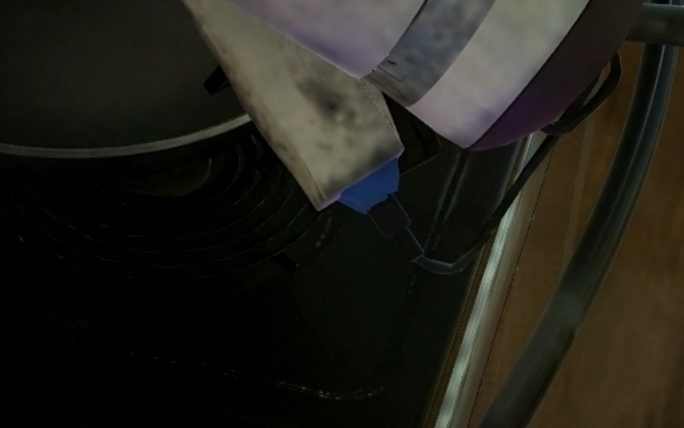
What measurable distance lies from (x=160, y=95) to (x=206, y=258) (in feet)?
0.381

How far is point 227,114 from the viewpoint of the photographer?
3.789 feet

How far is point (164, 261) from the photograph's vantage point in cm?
107.7

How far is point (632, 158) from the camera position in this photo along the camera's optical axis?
128.2 cm

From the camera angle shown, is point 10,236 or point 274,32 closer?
point 274,32

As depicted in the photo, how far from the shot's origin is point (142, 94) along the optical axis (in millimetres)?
1162

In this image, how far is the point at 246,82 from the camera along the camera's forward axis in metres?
0.900

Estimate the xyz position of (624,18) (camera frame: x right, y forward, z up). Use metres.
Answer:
(0.097, 0.805, 0.067)

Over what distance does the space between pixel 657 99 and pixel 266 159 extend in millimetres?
327

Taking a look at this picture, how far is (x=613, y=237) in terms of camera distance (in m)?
1.238

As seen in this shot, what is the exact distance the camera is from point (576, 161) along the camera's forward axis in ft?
5.511

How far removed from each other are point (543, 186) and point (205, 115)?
30.2cm

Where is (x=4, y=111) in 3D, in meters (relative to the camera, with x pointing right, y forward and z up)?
(-0.164, 1.144, 0.050)

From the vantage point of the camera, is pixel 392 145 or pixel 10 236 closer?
pixel 392 145

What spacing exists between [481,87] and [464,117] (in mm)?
16

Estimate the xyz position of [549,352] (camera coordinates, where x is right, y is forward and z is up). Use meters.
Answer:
(0.103, 1.168, -0.069)

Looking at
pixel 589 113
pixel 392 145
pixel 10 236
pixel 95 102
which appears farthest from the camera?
pixel 95 102

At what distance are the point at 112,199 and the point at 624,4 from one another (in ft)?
1.215

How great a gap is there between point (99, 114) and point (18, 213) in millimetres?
79

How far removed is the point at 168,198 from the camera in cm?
110.9

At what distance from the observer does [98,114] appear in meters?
1.148

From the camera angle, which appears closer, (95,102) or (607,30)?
(607,30)

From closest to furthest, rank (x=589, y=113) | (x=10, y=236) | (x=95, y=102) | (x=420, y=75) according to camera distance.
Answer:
1. (x=420, y=75)
2. (x=589, y=113)
3. (x=10, y=236)
4. (x=95, y=102)
